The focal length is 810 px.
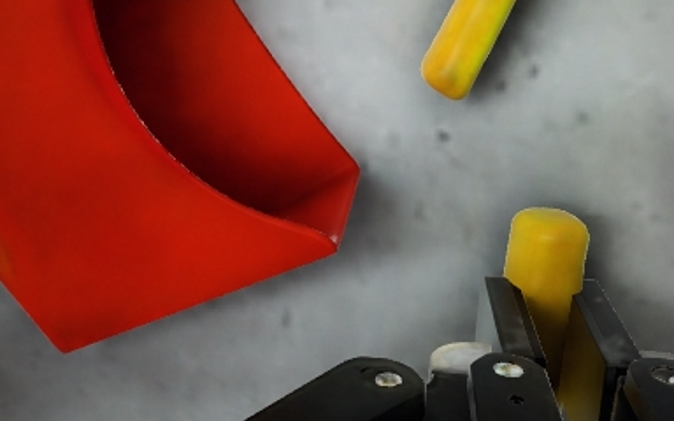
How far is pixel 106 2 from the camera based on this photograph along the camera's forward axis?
155mm

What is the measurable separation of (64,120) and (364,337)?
3.16 inches

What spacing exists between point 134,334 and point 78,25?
0.08m

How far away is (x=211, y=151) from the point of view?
0.537ft

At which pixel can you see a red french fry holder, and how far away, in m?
(146, 160), 0.133 m

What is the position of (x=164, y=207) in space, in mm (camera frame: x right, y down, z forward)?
(-29, 0, 136)

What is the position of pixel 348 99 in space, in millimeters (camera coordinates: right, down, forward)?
(2, -22, 161)

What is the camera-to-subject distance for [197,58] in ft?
0.52

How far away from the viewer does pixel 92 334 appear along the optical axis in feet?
0.50

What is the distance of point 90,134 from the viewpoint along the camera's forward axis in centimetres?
13.4

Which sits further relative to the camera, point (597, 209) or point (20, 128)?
point (597, 209)

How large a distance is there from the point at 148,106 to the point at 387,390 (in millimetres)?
80

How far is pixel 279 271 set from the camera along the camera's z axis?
0.14 meters

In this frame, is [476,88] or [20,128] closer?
[20,128]

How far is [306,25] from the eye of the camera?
15.7cm

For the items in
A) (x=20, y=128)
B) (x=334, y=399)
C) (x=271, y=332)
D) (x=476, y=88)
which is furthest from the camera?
(x=271, y=332)

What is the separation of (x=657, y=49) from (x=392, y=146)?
53mm

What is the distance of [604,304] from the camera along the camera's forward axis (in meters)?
0.15
